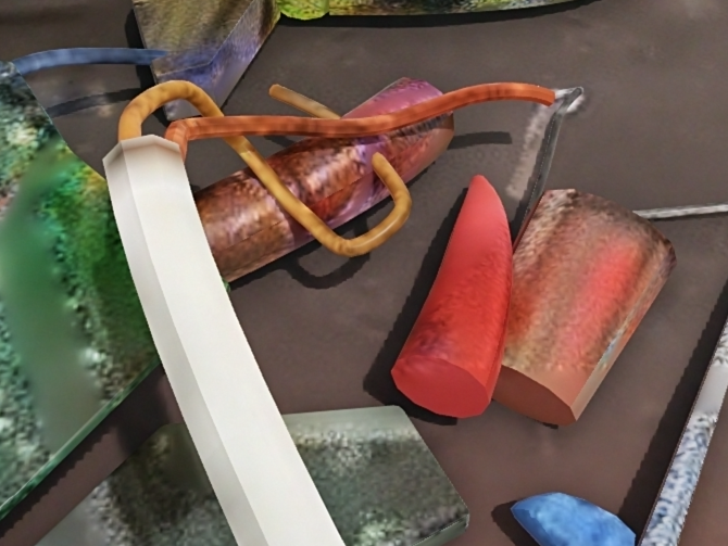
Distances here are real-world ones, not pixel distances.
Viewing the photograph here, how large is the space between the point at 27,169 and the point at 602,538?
0.104m

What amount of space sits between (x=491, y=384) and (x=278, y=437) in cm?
6.3

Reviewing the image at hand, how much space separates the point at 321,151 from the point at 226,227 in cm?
2.1

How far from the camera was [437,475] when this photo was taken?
0.478 feet

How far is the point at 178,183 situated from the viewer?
4.02 inches

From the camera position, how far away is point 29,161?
0.158m

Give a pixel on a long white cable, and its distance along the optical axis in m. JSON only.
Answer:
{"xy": [264, 479], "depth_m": 0.083}

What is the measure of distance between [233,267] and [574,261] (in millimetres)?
56

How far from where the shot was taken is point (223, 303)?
0.311 feet

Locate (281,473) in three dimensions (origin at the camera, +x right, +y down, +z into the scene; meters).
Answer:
(-0.007, 0.017, 0.084)

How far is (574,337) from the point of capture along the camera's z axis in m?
0.149

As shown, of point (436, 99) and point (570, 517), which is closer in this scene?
point (570, 517)

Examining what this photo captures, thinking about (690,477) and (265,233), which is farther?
(265,233)

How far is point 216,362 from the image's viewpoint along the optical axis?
90 mm

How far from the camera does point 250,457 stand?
0.084m

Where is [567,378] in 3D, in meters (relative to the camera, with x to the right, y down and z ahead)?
(0.031, 0.016, 0.147)

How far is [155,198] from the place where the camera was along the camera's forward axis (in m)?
0.100

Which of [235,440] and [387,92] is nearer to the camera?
[235,440]

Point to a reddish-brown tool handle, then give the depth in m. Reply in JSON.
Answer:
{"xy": [563, 316], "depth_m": 0.151}
